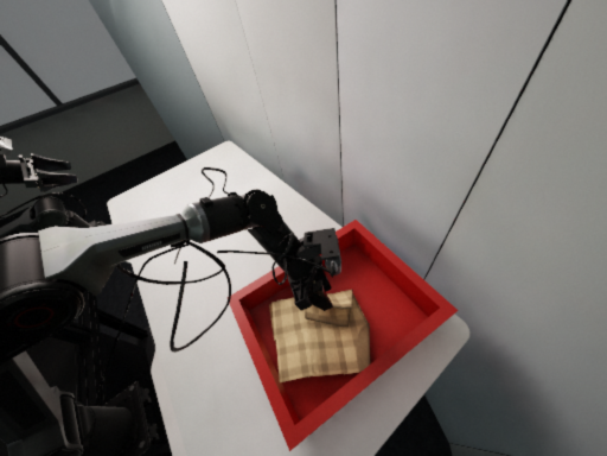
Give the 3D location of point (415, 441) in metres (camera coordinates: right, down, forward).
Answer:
(0.446, 0.848, 0.930)

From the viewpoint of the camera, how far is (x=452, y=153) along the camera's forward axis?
43.2cm

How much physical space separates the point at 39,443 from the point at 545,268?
719mm

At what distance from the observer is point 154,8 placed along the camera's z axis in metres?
0.91

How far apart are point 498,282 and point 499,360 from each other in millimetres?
197

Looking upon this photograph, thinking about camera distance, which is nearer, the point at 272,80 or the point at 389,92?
the point at 389,92

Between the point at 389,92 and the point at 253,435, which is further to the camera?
the point at 389,92

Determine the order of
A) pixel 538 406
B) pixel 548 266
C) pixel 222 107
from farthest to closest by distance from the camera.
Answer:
pixel 222 107, pixel 538 406, pixel 548 266

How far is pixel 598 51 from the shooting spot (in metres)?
0.23

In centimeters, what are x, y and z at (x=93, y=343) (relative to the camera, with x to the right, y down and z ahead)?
(-53.4, 29.3, 59.2)

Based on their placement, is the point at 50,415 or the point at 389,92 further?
the point at 389,92

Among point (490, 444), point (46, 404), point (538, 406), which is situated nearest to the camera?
point (46, 404)

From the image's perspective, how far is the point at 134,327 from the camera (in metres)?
1.06

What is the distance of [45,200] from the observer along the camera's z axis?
0.68m

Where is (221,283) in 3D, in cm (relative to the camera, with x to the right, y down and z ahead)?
(-23.1, 15.4, 65.4)

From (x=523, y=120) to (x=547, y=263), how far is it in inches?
8.10

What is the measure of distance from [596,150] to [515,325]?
1.070ft

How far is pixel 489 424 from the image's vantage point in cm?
60.6

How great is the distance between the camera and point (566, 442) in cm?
40.0

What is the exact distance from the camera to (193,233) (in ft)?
1.00

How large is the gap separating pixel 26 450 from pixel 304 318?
41.5 centimetres

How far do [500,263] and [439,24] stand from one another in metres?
0.40

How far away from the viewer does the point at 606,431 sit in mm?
331
